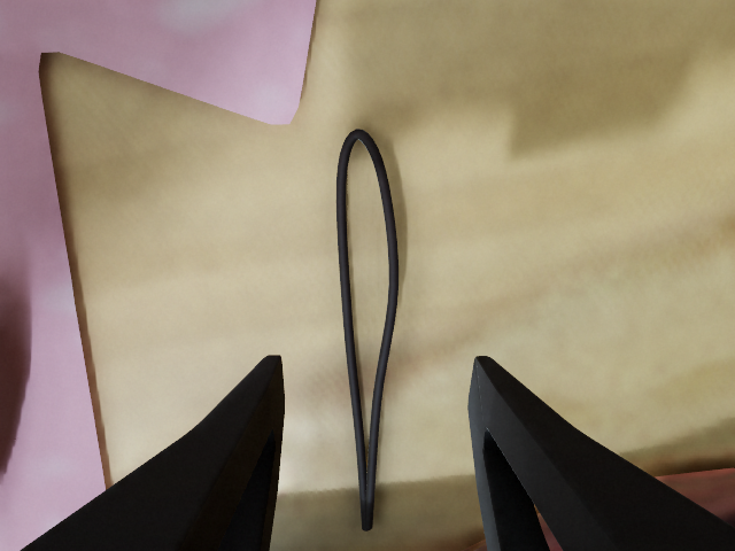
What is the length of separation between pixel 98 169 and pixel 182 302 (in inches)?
1.70

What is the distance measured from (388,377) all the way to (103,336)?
0.279 ft

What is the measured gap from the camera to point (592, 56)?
155mm

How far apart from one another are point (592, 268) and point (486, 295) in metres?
0.032

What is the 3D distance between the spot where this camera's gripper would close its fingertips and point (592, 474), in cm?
5.4

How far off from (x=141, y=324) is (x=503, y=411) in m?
0.116

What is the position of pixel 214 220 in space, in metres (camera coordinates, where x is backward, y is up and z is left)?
(-0.162, 0.015, 0.043)

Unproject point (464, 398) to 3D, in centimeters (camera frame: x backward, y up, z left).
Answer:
(-17.5, -3.8, -3.0)

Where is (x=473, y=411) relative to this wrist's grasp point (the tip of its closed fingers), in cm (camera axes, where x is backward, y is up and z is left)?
(0.3, -0.6, -1.9)

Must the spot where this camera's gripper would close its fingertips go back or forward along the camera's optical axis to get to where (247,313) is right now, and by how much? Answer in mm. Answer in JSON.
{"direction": "forward", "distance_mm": 50}

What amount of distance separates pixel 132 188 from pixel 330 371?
7.7 cm

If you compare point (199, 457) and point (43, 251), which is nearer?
point (199, 457)

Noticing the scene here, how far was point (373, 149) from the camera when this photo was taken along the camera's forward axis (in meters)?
0.152

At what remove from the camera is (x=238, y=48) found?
148mm

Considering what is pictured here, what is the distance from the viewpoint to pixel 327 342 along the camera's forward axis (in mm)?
170

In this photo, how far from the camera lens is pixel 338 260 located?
6.49 inches

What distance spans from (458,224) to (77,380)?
0.120 meters

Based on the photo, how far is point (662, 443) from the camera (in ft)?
0.589

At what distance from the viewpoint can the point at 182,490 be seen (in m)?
0.065

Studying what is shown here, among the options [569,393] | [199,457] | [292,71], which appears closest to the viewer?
[199,457]

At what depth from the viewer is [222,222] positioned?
162 millimetres

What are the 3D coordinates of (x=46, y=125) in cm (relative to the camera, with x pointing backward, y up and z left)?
(-15.5, 4.1, 8.7)

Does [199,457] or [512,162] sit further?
[512,162]

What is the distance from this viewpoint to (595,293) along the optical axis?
169 mm

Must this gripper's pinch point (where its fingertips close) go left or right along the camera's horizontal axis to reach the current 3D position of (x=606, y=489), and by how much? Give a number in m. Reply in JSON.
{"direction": "right", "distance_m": 0.026}

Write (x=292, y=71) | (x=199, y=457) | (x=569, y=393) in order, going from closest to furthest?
(x=199, y=457) < (x=292, y=71) < (x=569, y=393)
